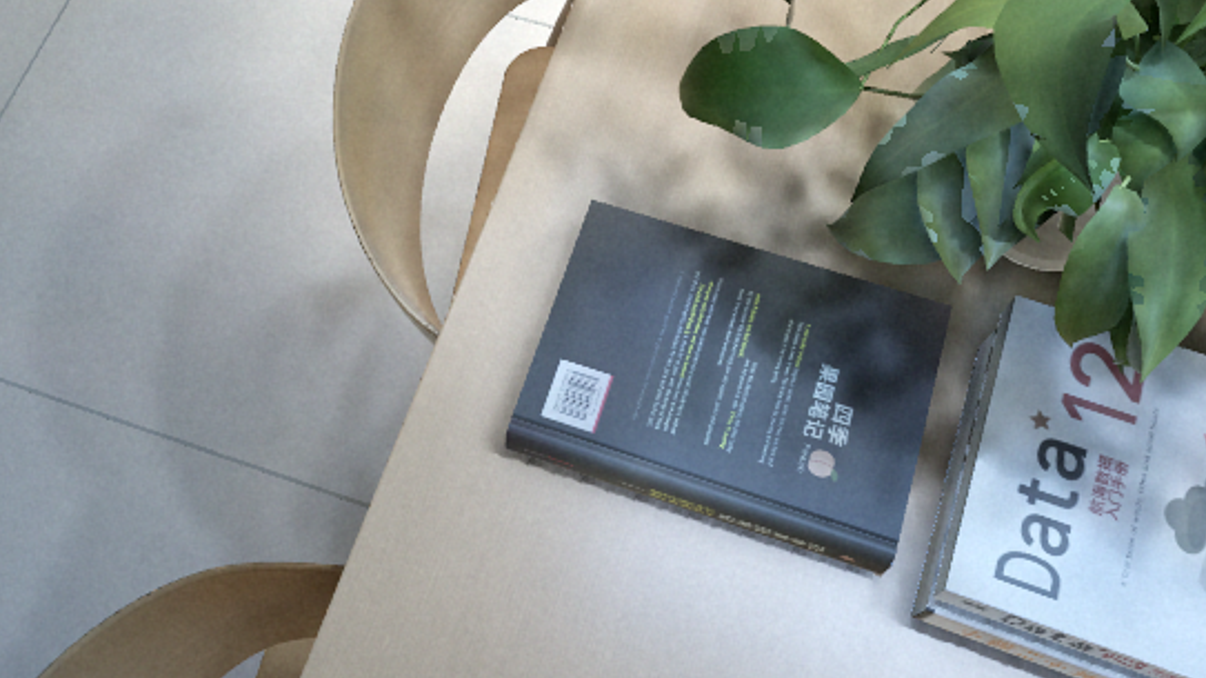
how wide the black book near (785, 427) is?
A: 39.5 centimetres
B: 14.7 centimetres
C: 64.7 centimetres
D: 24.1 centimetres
D: 24.1 centimetres
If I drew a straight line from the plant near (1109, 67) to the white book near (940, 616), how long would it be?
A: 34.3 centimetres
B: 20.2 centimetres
A: 34.3 centimetres
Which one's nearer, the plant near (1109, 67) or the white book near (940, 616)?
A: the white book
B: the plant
B: the plant
